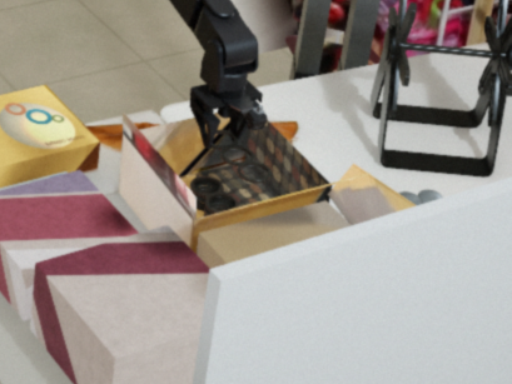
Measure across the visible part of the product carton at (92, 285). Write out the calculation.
Actual span ≈ 26.0 cm
Edges: (33, 333), (168, 226)
Span in the image = √((168 − 33)² + (333 − 226)²) = 172 px
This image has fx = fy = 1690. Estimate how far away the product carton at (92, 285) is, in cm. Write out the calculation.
Distance = focal length × actual span / span in the image = 1690 × 26.0 / 172 = 255.5 cm
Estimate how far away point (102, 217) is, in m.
2.632
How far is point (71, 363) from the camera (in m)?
2.414
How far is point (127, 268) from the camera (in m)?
2.462
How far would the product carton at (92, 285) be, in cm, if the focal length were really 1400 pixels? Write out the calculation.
Distance = focal length × actual span / span in the image = 1400 × 26.0 / 172 = 211.6 cm
